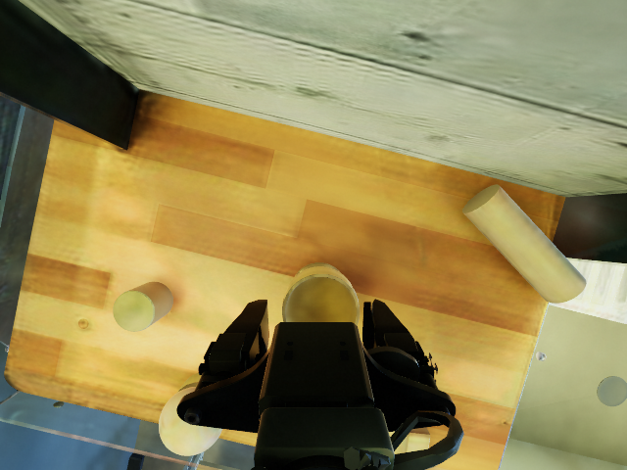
distance between the small cylinder at column 129, row 313 and the long cylinder at column 555, row 281: 29 cm.
distance between the spot at pixel column 567, row 13 and the spot at pixel column 199, row 194: 22 cm.
distance between the spot at pixel column 435, row 13 and the spot at pixel column 469, row 256: 19 cm.
distance between the spot at pixel column 297, row 350 and the spot at pixel column 422, row 68: 10 cm.
more distant: the spot at pixel column 469, row 256 or the spot at pixel column 297, row 350: The spot at pixel column 469, row 256.
far object the small cylinder at column 129, row 313 vs the spot at pixel column 567, row 13: The small cylinder at column 129, row 313.
distance camera to the long cylinder at column 555, row 281: 22 cm.
camera distance the spot at pixel column 422, row 68 minus the spot at pixel column 435, row 13: 3 cm.
